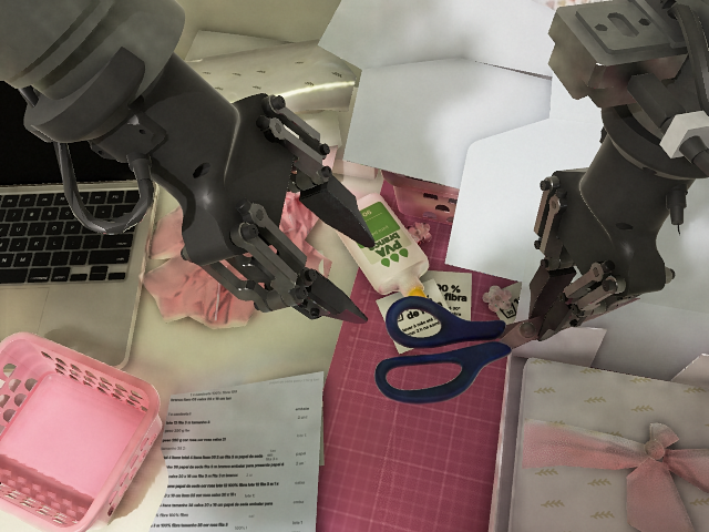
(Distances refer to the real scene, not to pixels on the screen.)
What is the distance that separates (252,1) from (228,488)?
1.641 ft

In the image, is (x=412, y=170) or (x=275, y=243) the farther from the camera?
(x=412, y=170)

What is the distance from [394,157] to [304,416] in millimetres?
243

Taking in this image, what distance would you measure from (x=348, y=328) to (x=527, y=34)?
1.064 feet

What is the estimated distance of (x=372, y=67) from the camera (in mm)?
606

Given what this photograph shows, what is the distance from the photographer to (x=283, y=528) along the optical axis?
508 millimetres

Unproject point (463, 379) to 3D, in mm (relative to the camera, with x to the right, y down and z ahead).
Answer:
(76, 79, 447)

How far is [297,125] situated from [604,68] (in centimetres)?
15.1

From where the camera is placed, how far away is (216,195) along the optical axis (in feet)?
0.924

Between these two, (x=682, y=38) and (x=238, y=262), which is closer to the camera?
(x=682, y=38)

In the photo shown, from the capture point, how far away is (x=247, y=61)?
2.258 feet

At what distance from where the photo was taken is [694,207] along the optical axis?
1.812 feet

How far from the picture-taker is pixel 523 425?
526mm

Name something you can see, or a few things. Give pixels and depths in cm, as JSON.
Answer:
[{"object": "blue scissors", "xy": [481, 333], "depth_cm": 45.9}, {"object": "small pink basket", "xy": [98, 432], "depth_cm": 57.0}]

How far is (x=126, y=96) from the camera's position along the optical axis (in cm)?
23.6

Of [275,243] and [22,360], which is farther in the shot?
[22,360]

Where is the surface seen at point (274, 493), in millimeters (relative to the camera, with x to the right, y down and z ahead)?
(-65, 185, 526)

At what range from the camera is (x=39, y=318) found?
24.57 inches
